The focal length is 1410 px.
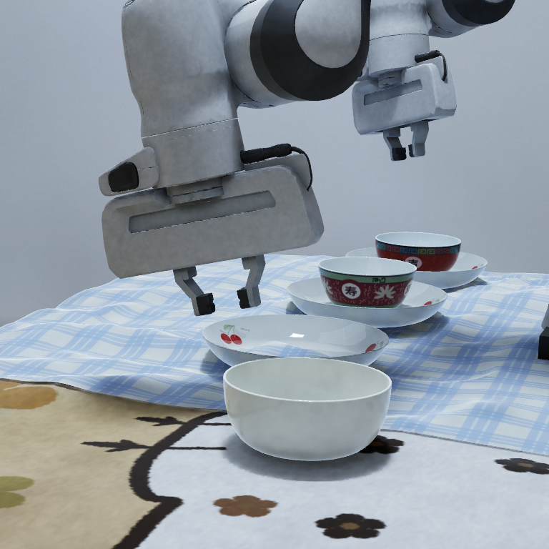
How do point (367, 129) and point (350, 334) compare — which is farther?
point (367, 129)

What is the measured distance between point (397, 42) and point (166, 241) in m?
0.779

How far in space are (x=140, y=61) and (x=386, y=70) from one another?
0.782 m

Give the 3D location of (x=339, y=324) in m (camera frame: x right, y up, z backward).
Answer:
(0.069, -0.054, -1.506)

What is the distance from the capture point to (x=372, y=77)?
2.014 metres

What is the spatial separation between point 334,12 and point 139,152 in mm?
211

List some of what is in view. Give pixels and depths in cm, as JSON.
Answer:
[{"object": "plain white bowl", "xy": [292, 424], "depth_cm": 109.2}]

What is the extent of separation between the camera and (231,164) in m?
1.227

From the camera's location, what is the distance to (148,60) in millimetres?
1210

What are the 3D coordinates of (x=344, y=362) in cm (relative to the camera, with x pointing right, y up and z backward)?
(6.1, -7.6, -121.0)

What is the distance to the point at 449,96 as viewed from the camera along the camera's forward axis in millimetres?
1895

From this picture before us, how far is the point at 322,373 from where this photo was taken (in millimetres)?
1218

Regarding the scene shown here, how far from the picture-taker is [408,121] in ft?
6.371

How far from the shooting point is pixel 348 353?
146.4 cm

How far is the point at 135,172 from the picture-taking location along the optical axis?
1241 mm

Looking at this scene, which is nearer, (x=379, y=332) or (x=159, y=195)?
(x=159, y=195)

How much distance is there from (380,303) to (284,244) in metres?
0.416

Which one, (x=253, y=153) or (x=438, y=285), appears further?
(x=438, y=285)
